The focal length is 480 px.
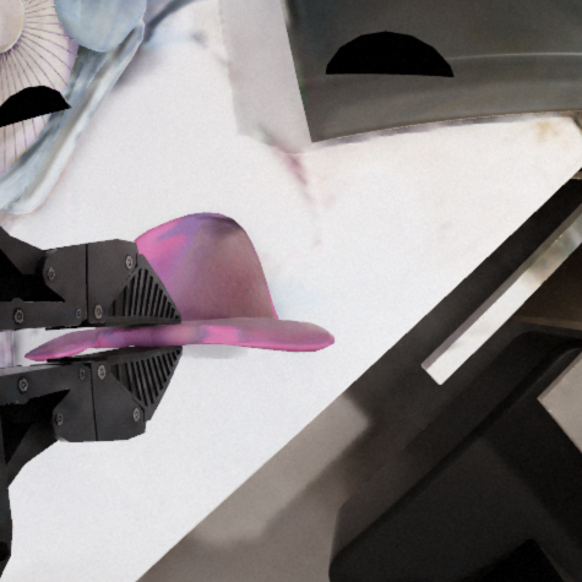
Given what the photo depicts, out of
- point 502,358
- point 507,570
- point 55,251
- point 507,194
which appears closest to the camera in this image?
point 55,251

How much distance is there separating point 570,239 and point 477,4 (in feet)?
0.88

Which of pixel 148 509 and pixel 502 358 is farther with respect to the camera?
pixel 502 358

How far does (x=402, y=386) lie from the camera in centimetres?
100.0

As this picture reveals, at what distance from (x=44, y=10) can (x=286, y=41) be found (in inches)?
6.01

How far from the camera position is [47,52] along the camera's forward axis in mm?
246

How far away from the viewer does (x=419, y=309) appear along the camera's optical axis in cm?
27.9

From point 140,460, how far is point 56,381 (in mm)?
211

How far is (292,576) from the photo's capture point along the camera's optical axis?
1022 millimetres

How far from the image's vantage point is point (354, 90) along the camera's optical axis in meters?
0.24

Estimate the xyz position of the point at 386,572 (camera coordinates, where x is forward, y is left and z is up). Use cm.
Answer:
(69.1, -15.5, -46.2)

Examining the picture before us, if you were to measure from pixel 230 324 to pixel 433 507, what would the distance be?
61.7 cm

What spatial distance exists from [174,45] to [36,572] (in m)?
0.42

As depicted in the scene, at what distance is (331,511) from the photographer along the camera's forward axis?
3.325 ft

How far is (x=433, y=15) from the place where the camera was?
227mm

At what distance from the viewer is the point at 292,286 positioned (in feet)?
0.95

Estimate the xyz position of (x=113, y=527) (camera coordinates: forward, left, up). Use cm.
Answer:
(30.4, 13.2, -16.5)

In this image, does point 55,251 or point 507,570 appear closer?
point 55,251

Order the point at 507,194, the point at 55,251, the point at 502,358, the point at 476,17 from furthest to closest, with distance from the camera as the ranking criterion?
the point at 502,358, the point at 507,194, the point at 476,17, the point at 55,251

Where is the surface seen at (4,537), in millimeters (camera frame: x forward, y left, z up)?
(69, 53, -41)

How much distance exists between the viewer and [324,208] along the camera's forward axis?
289mm

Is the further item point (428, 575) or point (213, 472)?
point (428, 575)

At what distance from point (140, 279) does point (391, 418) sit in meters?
0.92
